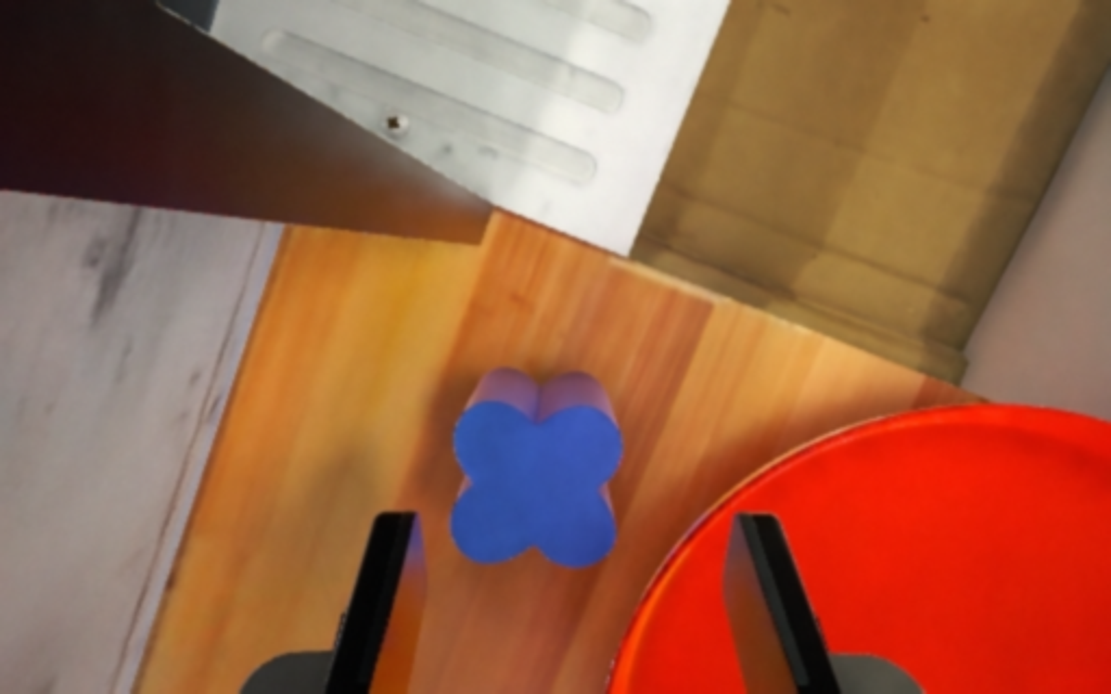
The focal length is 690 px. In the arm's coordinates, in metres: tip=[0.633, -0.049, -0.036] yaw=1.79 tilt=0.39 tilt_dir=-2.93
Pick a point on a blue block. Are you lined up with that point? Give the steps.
Blue block: pixel (556, 506)
Where the gripper would land: (574, 501)
Offset right in the image ≈ -0.003 m
Offset up in the image ≈ -0.001 m
Image right, in the arm's axes = (cos(yaw), sin(yaw)) = (cos(1.79), sin(1.79)) = (-0.217, 0.976)
Image up, in the arm's axes = (-sin(yaw), cos(yaw)) = (-0.976, -0.217)
Move = offset right · image right + offset up · image up = -0.003 · (-0.217, 0.976) + (-0.001) · (-0.976, -0.217) = (0.002, -0.003) m
Goal = tip + move = (0.633, -0.049) + (0.002, -0.003) = (0.635, -0.052) m
Length of the move = √(0.002² + (-0.003)²) = 0.004 m
Lined up (within 0.02 m)? 0.004 < 0.02, so yes
